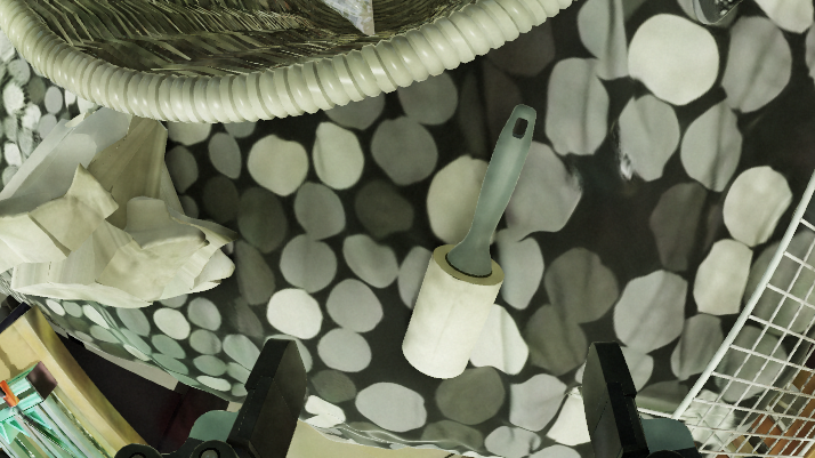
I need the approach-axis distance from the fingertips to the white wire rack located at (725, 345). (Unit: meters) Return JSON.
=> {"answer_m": 0.109}
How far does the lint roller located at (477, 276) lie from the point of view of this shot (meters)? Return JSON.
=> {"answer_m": 0.353}
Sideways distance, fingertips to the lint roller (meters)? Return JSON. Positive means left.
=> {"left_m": -0.014}
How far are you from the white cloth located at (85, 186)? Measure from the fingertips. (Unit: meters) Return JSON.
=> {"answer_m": 0.222}
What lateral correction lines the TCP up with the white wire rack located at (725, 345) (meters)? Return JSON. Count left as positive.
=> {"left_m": -0.204}
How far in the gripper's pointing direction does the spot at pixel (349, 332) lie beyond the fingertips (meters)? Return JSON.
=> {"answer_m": 0.203}
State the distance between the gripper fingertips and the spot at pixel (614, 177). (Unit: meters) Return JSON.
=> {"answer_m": 0.294}
